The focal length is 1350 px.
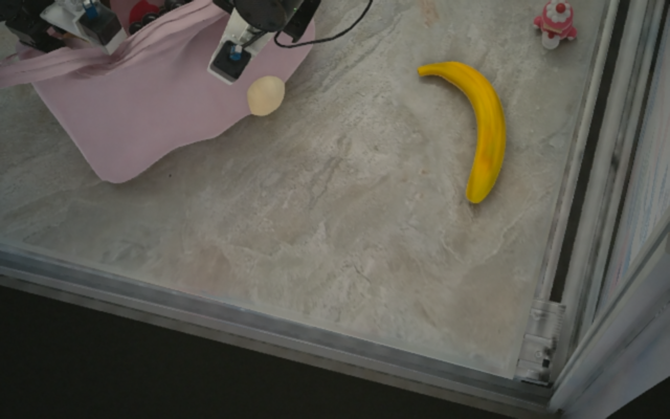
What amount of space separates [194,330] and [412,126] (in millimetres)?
371

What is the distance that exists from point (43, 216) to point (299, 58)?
0.360 metres

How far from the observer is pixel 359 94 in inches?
62.95

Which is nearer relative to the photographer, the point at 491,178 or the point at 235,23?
the point at 235,23

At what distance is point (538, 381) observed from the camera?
4.988ft

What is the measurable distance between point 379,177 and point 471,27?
0.212 m

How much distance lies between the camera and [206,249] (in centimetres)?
157.8

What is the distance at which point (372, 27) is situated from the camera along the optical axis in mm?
1615

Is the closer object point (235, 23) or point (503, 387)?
point (235, 23)

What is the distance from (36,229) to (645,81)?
0.746 m

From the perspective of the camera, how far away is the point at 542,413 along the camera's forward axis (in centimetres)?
156.7

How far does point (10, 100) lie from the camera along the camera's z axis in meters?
1.645

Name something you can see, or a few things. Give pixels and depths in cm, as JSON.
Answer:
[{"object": "pale yellow fake fruit", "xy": [269, 100], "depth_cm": 156.1}, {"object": "yellow banana", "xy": [475, 88], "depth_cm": 155.4}]

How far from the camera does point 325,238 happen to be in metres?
1.566

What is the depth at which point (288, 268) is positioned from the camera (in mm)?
1562

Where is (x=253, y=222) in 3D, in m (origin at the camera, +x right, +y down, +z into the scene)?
(-0.095, 0.015, 1.579)

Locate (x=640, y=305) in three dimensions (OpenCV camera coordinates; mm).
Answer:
(163, 51, 722)
